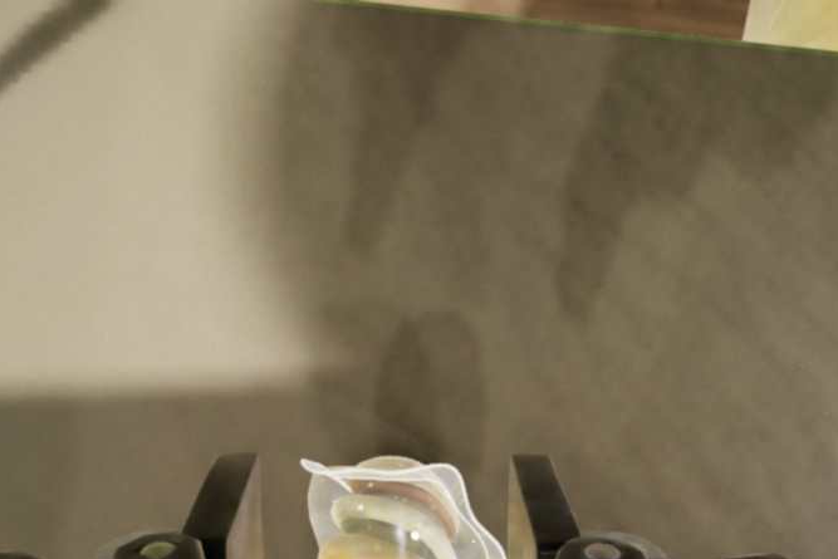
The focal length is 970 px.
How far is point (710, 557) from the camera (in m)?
0.197
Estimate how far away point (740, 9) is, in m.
1.157
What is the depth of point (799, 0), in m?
0.398
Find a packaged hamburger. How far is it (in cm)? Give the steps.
Position in the image: (367, 533)
Edge pixels: (314, 533), (482, 526)
Apparent span = √((482 - 314)² + (533 - 526)²) = 168 px
True span ≈ 3.2 cm
Distance = focal length × true span / apparent span = 970 × 3.2 / 168 = 18.5 cm
